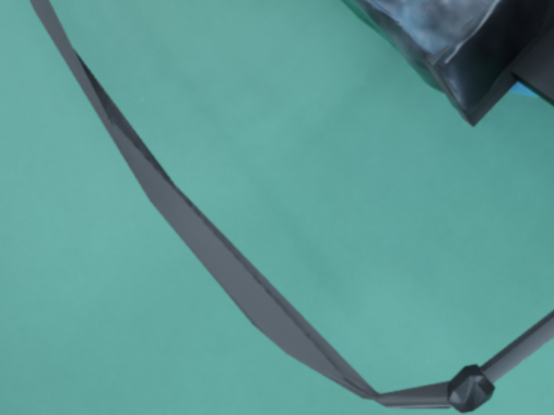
Find the distance between pixel 39,232 and the camera. A rough figure will do. Spell it out.
Forty-one centimetres

Between pixel 343,309 and pixel 476,104, what's closest to the camera?
Pixel 476,104

distance from camera to pixel 22,367? A rough figure will do. Spell it out.
Forty-one centimetres

How much distance separates the camera from pixel 43,391? A rough figure will do. Spell it out.
Forty-one centimetres

Pixel 231,46 is less than 20 centimetres from camera, true?
No

Checking: how far is pixel 216,107 from my camera right now? A rough figure will do. Spell it out.
Thirty-eight centimetres

I need the actual distance from pixel 231,46 to pixel 22,367, not the on-screen one. A rough figure will do. Spell it out.
Seventeen centimetres

